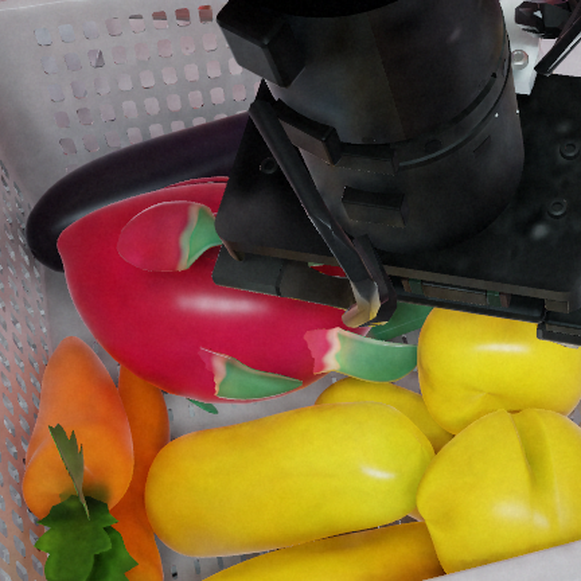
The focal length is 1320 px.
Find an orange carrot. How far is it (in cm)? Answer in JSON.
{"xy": [74, 449], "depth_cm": 42.6}
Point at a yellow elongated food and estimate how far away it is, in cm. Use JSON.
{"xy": [378, 480], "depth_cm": 45.4}
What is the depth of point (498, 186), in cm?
33.6
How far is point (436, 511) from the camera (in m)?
0.456
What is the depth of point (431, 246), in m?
0.343
